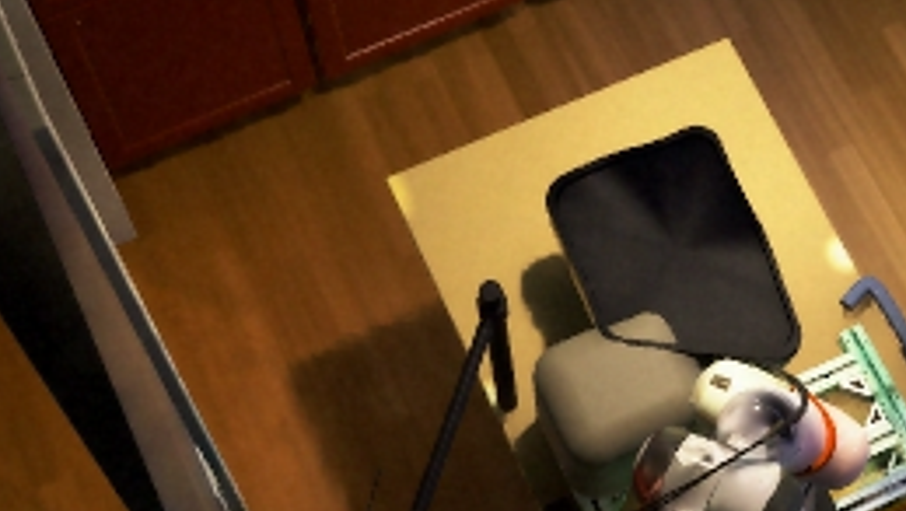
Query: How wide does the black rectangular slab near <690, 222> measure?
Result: 0.28 meters
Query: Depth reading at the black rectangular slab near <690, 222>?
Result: 3.45 meters
